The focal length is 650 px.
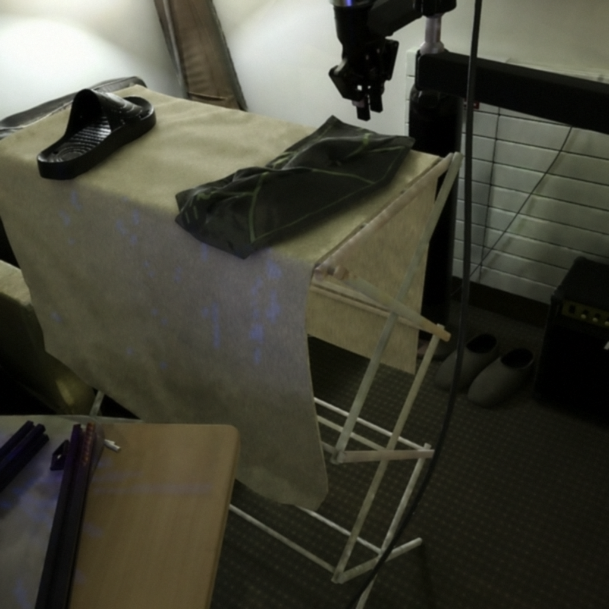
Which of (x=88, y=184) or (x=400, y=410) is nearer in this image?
(x=88, y=184)

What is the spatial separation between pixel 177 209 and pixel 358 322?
539 millimetres

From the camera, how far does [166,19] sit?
89.72 inches

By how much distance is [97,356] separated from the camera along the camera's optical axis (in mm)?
1267

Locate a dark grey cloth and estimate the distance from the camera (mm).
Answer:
[247,217], 843 mm

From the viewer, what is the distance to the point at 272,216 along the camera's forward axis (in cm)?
83.6

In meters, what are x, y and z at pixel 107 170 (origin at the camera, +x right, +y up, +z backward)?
(-0.315, 0.213, -1.034)

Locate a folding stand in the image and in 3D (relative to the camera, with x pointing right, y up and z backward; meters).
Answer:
[366, 234], at (0.081, 0.092, -0.846)

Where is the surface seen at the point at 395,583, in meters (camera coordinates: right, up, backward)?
(0.215, -0.659, -1.526)

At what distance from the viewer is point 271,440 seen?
107.0 centimetres

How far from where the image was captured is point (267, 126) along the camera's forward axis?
1.140 meters

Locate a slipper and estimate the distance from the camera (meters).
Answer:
[495,382], 1.955 meters

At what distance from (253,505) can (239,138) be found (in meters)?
1.033

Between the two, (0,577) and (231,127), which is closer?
(0,577)

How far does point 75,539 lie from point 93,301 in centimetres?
60.2

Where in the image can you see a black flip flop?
(97, 131)

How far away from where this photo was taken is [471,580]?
4.987 ft

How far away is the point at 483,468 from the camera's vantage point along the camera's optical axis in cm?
177.9

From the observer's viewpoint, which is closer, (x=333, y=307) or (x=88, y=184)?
(x=88, y=184)

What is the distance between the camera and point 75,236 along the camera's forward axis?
3.567 feet

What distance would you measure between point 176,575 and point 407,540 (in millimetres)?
1107
